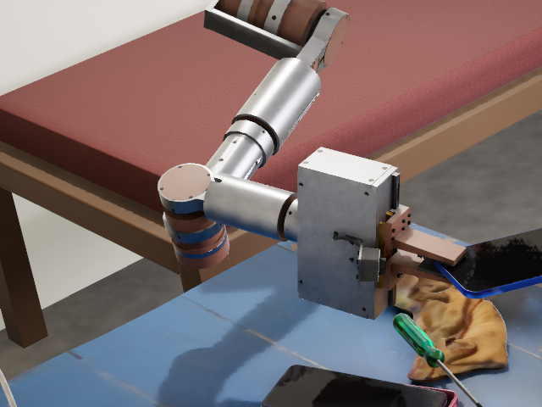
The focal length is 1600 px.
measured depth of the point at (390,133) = 2.75m
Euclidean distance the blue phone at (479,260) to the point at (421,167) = 1.35m
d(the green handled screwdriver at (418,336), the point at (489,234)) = 1.83m
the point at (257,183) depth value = 1.54m
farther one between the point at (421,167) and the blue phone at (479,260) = the point at (421,167)
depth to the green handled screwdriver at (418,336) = 1.55m
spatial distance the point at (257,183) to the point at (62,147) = 1.37m
